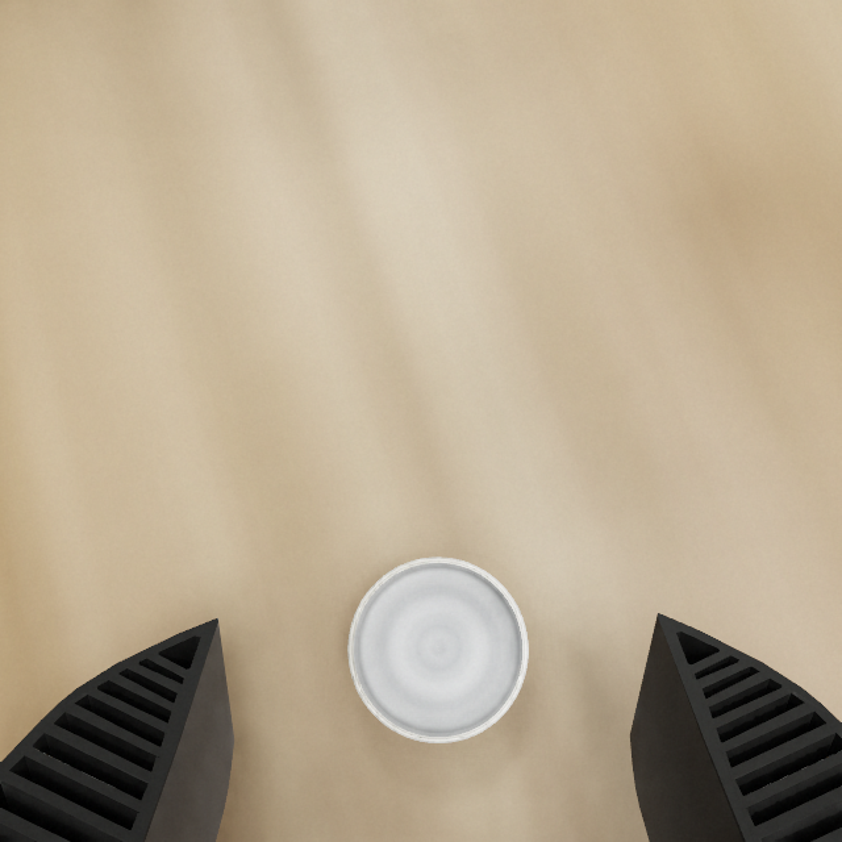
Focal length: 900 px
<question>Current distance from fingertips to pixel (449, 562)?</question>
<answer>It measures 3.6 cm.</answer>
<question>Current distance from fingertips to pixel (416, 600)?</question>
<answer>It measures 4.7 cm.</answer>
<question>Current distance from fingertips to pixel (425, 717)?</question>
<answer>It measures 4.7 cm.</answer>
